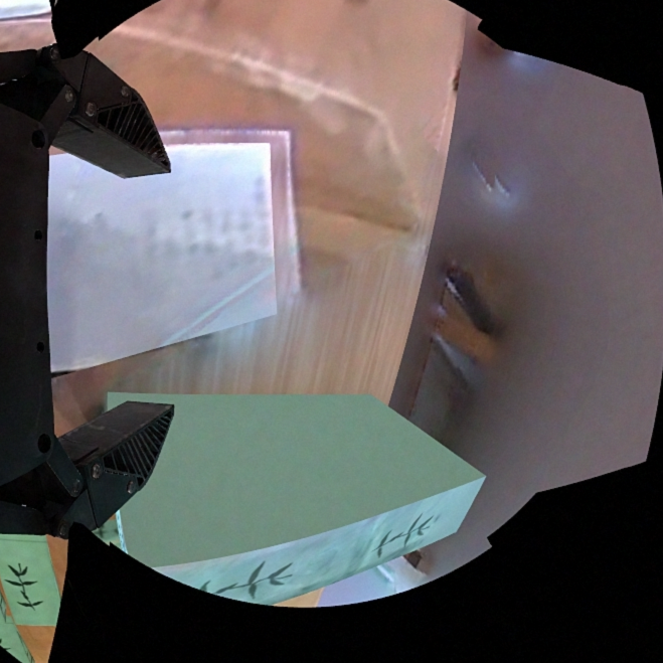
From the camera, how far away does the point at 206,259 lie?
9.96 inches

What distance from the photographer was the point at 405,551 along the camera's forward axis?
248 millimetres

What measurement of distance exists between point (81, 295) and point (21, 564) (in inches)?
10.58

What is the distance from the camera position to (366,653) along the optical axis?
13 mm

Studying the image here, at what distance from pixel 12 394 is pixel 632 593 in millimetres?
91

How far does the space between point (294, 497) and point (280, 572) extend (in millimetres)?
44

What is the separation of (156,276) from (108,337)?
0.055 metres

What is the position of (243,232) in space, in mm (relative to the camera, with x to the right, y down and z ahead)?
(-62, -70, 262)

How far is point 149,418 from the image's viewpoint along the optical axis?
145 millimetres

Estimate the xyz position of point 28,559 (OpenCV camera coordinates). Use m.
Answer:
(-0.269, 0.215, 0.229)

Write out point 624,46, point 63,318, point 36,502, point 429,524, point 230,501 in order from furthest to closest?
point 429,524
point 63,318
point 230,501
point 36,502
point 624,46

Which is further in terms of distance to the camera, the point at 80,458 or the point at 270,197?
the point at 270,197

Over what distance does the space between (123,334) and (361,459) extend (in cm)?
18.6

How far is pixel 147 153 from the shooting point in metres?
0.130

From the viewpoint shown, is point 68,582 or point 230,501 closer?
point 68,582

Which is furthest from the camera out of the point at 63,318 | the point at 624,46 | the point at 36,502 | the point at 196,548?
the point at 63,318

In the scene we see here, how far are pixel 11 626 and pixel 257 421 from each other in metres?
0.407

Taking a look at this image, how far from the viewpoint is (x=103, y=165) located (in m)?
0.131

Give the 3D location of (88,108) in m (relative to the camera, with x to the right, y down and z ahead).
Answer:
(-0.075, -0.068, 0.087)

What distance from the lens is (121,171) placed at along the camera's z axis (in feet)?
0.467

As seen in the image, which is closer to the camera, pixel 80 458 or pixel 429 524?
pixel 80 458

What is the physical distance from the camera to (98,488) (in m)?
0.102

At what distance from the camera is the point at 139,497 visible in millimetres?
159
